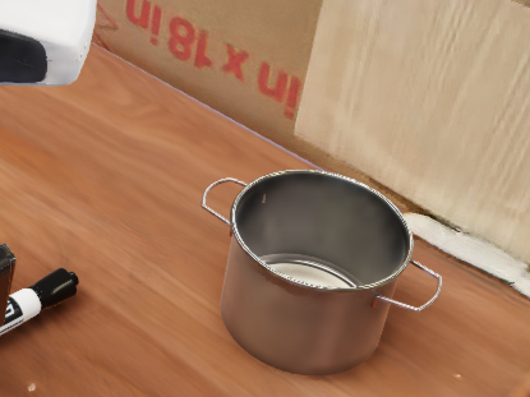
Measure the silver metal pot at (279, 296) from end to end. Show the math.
Actual span ≈ 11.3 cm
Endpoints: (307, 169), (345, 371)
Span in the image = √((345 − 307)² + (371 − 169)²) = 206 px
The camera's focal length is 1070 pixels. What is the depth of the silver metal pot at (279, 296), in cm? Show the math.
Depth = focal length × actual span ÷ span in the image = 1070 × 11.3 ÷ 206 = 58.7 cm
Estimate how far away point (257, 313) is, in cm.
55.9
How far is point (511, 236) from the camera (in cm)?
64.5
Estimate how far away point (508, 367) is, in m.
0.584
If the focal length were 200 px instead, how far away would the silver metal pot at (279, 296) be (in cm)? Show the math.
Depth = focal length × actual span ÷ span in the image = 200 × 11.3 ÷ 206 = 11.0 cm
